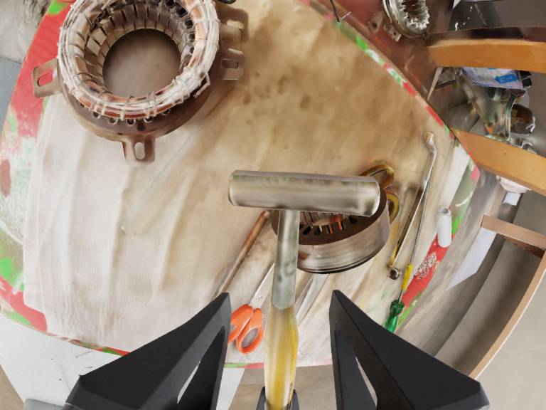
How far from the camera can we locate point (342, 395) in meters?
0.074

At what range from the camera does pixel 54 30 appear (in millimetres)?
118

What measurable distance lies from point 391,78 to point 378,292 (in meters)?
0.304

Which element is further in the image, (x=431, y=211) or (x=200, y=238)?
(x=431, y=211)

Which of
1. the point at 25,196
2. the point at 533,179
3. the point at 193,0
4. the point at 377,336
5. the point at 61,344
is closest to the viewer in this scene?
the point at 377,336

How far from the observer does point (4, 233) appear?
0.147 metres

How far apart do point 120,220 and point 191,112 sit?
0.114 metres

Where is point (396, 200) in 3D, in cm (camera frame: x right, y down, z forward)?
(14.7, -0.6, 28.4)

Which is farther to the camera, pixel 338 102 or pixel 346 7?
pixel 346 7

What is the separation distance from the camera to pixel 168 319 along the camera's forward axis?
24.2cm

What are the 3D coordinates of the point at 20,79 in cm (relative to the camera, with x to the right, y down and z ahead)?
(-20.6, -10.2, 11.8)

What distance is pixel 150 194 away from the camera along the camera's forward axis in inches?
7.75

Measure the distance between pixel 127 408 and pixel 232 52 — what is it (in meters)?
0.183

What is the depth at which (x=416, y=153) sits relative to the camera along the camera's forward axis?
0.297 metres

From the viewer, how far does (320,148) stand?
242 millimetres

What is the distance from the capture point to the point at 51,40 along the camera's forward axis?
0.120 meters

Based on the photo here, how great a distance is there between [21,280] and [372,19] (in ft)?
1.836
